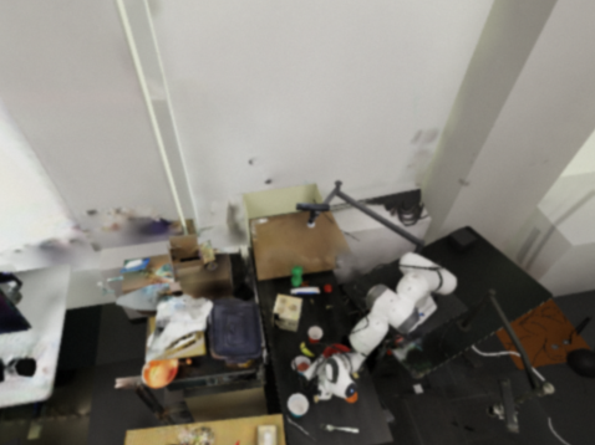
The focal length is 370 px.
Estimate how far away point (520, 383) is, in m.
2.63
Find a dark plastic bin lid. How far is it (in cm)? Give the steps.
Position in the image: (228, 326)
Endpoints: (209, 332), (260, 328)
Size in pixels = sqrt((260 - 209)**2 + (332 - 328)**2) = 51 px
True size ~ 27.2 cm
Distance = focal length * true size / size in pixels = 370 * 27.2 / 51 = 197.3 cm
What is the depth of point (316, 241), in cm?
229.1
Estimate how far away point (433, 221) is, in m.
2.61
